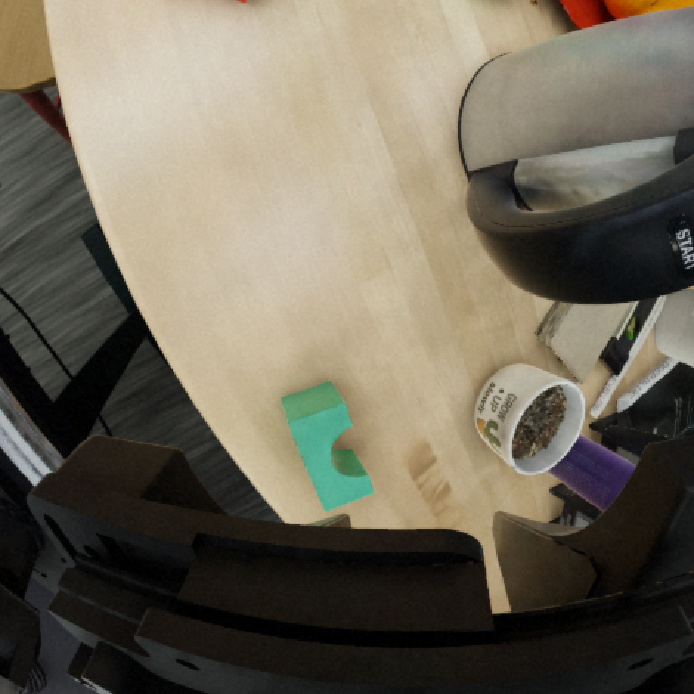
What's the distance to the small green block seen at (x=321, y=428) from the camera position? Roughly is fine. Close to 24 centimetres.
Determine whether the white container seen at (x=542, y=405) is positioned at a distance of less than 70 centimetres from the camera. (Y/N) Y
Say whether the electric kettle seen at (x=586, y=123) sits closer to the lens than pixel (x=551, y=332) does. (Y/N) Y
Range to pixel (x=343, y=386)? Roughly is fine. The depth is 28 centimetres.
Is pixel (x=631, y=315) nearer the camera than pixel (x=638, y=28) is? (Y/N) N
